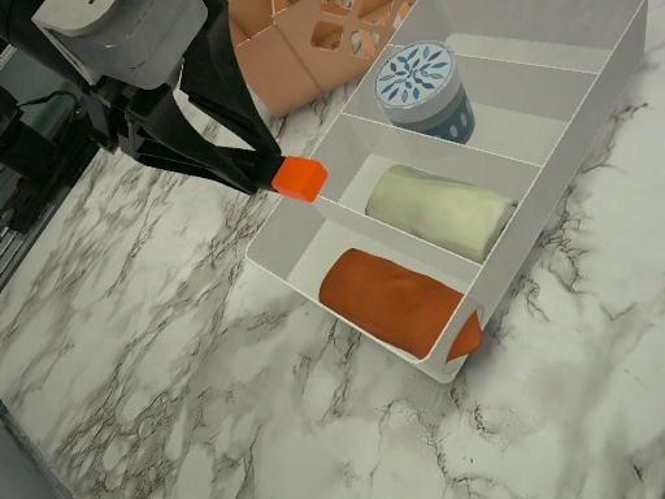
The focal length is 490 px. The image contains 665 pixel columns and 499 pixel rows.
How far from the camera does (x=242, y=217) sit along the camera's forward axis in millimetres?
484

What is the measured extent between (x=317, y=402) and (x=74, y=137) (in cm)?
55.4

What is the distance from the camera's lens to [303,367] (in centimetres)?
37.7

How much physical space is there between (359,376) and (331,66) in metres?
0.299

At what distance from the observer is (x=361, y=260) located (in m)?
0.351

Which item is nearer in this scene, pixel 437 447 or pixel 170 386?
pixel 437 447

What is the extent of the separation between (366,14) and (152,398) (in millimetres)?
441

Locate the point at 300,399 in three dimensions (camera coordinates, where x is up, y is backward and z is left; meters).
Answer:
(-0.112, -0.366, 0.024)

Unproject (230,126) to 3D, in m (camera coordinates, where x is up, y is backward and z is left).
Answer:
(0.082, -0.329, 0.068)

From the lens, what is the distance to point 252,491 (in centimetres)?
35.2

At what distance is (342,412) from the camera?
13.64 inches

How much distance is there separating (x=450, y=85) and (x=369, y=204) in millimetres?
102

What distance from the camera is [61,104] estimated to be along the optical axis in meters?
0.804

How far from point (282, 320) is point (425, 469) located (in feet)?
0.531

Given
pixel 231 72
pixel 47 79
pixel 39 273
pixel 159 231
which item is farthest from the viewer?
pixel 47 79

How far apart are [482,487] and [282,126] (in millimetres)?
380

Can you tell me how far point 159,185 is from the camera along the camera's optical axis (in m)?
0.575

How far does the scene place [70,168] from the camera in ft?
2.298

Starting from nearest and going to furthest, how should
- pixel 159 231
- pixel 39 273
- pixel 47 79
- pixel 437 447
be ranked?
pixel 437 447 → pixel 159 231 → pixel 39 273 → pixel 47 79

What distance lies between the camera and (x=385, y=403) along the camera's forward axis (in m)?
0.335

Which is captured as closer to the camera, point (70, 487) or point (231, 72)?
point (231, 72)

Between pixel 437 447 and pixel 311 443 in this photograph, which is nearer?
pixel 437 447

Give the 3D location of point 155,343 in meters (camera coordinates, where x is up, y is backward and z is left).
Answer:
(-0.089, -0.464, 0.168)
